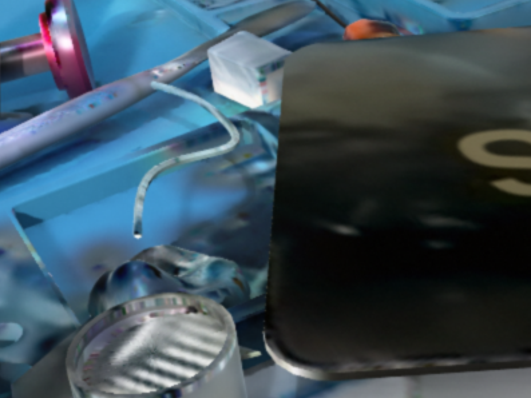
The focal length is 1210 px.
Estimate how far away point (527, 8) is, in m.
0.19
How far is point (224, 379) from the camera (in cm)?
11.9
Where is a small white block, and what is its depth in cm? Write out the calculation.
Pixel: (244, 62)
Edge pixels: (232, 99), (260, 37)
Apparent span = √((260 - 232)² + (99 - 37)²) = 68 px
Real span ≈ 1.1 cm
Distance = focal length · real span / apparent span = 1210 · 1.1 / 68 = 19.6 cm
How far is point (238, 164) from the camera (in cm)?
17.9
